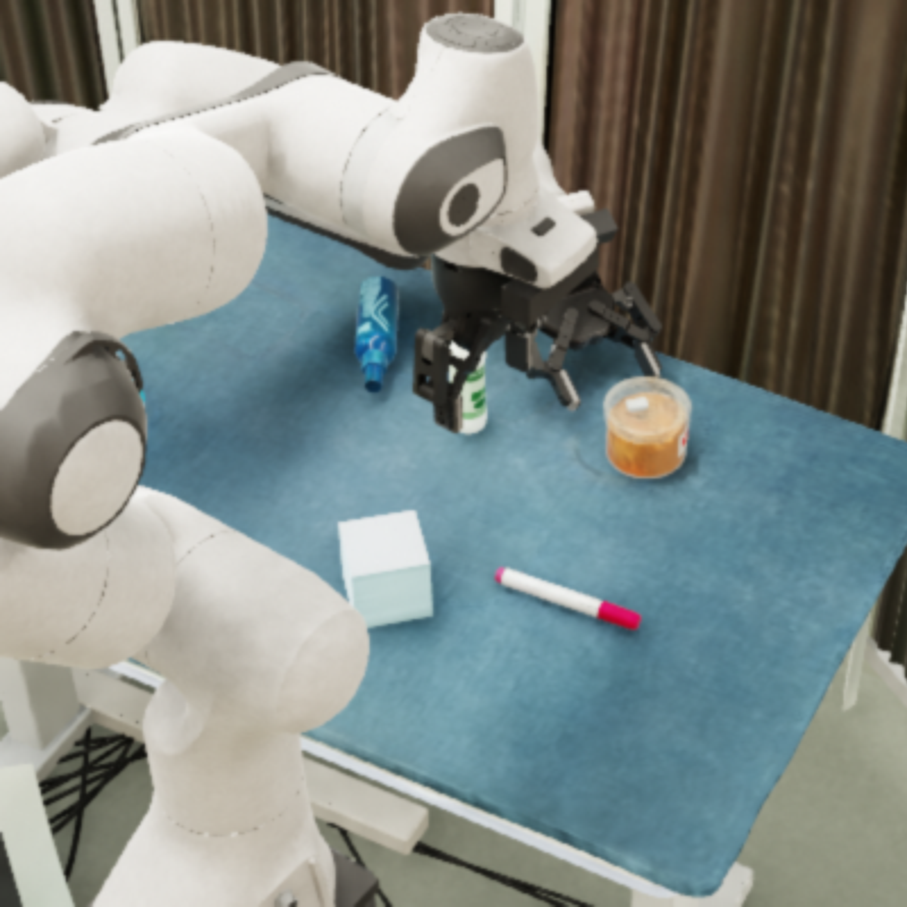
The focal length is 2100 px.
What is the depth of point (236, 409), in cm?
209.4
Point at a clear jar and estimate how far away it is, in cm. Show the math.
Pixel: (651, 459)
Opposite edges: (605, 451), (684, 456)
Size in the image = √((684 − 605)² + (456 − 451)²) = 79 px
Physical size ≈ 7.7 cm
Distance = focal length × physical size ÷ size in the image = 2100 × 7.7 ÷ 79 = 204.7 cm
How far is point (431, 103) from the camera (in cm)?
142.9
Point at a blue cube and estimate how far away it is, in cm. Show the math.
Pixel: (402, 565)
Opposite edges: (377, 517), (395, 623)
Size in the image = √((395 − 377)² + (623 − 517)²) = 108 px
Physical size ≈ 9.7 cm
Distance = focal length × physical size ÷ size in the image = 2100 × 9.7 ÷ 108 = 188.6 cm
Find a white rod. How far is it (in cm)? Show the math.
Pixel: (540, 590)
Opposite edges: (496, 574), (598, 608)
Size in the image = √((598 − 496)² + (608 − 574)²) = 108 px
Physical size ≈ 10.1 cm
Distance = focal length × physical size ÷ size in the image = 2100 × 10.1 ÷ 108 = 196.4 cm
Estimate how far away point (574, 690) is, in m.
1.859
